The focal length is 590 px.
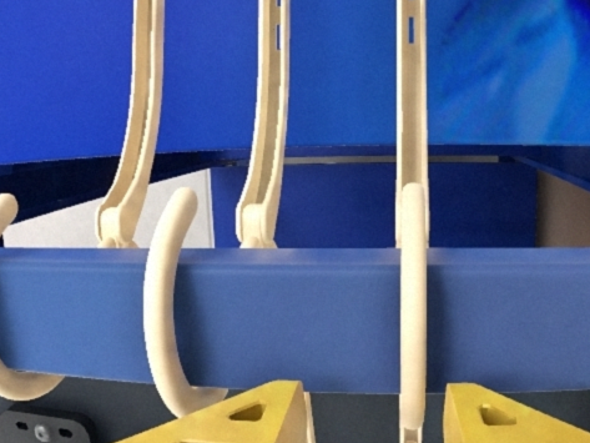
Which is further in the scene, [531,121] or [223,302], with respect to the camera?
[531,121]

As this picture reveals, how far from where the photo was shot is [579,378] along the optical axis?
96 millimetres

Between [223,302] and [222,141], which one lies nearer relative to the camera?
[223,302]

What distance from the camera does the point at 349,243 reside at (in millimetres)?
894

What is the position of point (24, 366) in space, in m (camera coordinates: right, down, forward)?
(-0.061, 0.031, 0.119)

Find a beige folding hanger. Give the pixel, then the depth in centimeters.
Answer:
[409,130], 18.3 centimeters

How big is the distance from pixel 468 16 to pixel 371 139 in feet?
0.24

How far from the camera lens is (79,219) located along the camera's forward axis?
1144 mm

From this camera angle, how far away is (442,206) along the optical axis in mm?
854

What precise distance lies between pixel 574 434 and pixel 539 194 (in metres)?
0.90

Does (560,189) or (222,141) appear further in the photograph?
(560,189)

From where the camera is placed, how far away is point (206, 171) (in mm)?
1069

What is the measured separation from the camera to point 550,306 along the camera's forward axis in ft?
0.31

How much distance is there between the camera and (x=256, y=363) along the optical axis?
10.7cm

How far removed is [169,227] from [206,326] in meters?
0.02

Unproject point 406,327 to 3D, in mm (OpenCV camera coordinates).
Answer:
(18, 17, 91)

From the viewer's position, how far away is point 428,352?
101 mm

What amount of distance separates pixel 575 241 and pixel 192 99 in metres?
0.56
